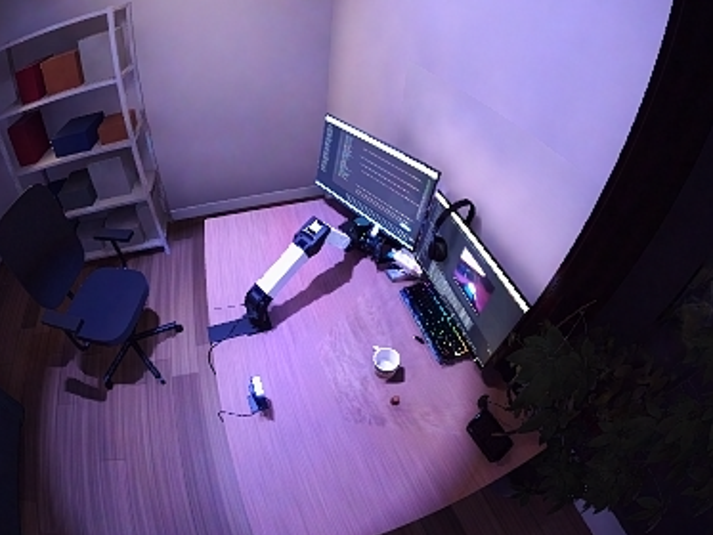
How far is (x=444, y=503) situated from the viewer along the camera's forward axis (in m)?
0.82

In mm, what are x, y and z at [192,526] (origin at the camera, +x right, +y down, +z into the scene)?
(-795, 1257, 1224)

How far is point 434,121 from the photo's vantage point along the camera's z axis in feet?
3.91

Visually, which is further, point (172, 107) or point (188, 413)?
point (172, 107)

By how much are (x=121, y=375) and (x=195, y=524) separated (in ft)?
3.21

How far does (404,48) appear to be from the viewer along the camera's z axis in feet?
4.08

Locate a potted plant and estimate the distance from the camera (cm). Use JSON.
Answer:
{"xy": [547, 377], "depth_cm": 52.5}

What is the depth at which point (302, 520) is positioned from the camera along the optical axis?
780mm

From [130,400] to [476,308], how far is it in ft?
6.20

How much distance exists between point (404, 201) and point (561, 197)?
0.64m

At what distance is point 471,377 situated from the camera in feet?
3.67

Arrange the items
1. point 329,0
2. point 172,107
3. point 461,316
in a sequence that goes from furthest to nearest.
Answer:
point 172,107 → point 329,0 → point 461,316

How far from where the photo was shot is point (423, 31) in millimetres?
1082

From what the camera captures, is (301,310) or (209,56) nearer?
(301,310)

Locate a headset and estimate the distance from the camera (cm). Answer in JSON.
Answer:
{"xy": [436, 253], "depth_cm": 113.0}

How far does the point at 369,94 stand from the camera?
1687 millimetres

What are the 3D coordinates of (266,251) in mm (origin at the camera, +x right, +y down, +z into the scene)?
(-393, -67, 1488)

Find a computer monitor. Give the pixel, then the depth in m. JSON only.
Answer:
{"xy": [478, 323], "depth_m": 1.019}

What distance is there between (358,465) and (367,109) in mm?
1671

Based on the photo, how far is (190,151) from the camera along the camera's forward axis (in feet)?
7.70
